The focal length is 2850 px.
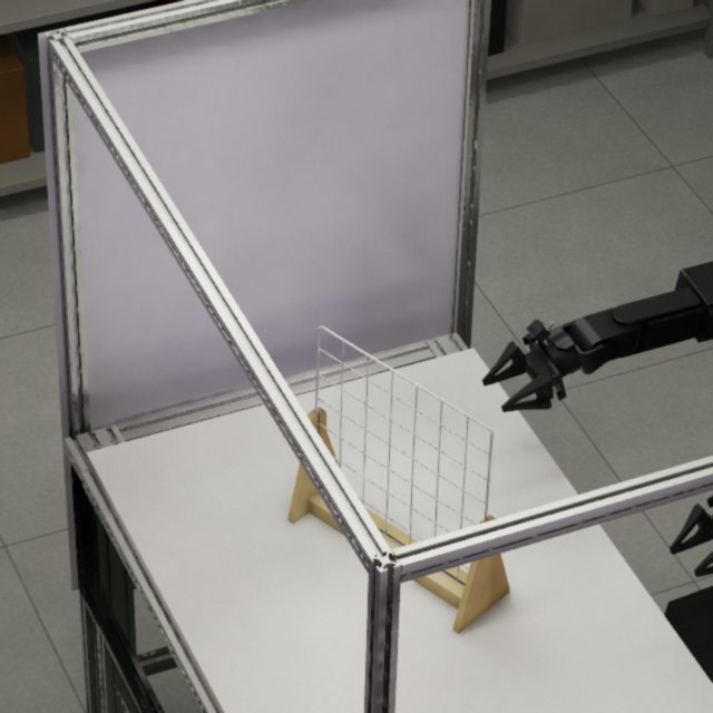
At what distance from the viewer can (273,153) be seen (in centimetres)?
456.0

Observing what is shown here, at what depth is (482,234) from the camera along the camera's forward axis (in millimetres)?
6340

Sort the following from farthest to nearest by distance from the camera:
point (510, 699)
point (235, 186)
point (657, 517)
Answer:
point (657, 517), point (235, 186), point (510, 699)

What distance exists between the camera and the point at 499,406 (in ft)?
15.617

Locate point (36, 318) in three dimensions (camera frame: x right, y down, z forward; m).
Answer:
(-0.684, -0.082, 6.091)

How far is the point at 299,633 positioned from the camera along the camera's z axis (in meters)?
4.355

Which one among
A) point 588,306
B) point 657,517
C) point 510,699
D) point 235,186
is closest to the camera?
point 510,699

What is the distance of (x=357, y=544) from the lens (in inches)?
135.26

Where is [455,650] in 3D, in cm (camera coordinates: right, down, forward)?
(15.0, 44.6, 433.5)

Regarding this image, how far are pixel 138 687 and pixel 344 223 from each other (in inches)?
33.58

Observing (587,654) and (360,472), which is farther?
(360,472)

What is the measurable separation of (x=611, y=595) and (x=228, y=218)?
863 millimetres

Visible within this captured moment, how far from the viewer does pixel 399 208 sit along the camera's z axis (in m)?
4.750

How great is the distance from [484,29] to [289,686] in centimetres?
109.2

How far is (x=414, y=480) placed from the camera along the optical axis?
461.8 cm

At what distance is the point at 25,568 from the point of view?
217.29 inches

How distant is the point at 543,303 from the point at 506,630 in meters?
1.878

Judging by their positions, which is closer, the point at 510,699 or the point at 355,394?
the point at 510,699

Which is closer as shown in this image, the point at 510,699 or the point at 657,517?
the point at 510,699

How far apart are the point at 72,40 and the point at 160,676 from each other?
152.3 cm

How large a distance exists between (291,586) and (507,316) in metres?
1.802

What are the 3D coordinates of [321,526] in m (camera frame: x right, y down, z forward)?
(-0.056, 0.270, 4.533)

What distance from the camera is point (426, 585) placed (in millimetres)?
4425
